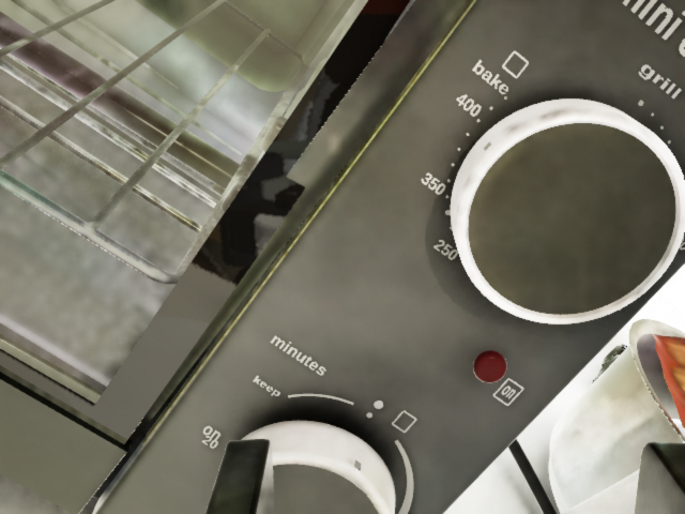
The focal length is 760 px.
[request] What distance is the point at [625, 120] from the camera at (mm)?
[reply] Its depth is about 128 millimeters.
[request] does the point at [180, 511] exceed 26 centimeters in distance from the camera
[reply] no
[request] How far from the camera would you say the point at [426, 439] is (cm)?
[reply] It's roughly 18 centimeters from the lens.
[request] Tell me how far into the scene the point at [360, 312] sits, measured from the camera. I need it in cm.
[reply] Roughly 16 centimeters.
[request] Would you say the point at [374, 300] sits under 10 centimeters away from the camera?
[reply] no
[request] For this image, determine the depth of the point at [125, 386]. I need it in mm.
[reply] Looks like 174 millimeters.
